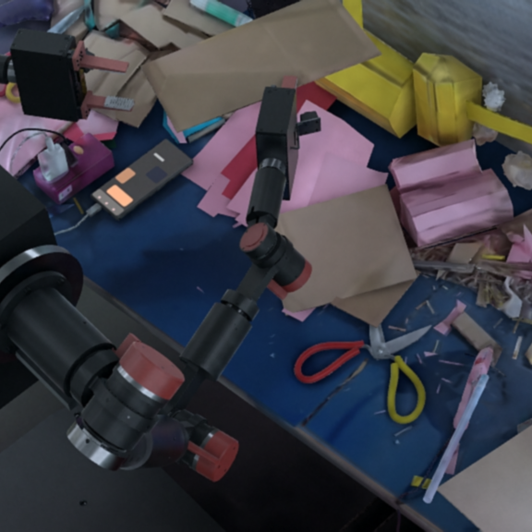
Need to know how long the phone seen at x=111, y=193 is before moving on. Measure in cm.
16
Along the viewing direction, how far away is the yellow faceted block seen at x=457, y=109 in cm?
278
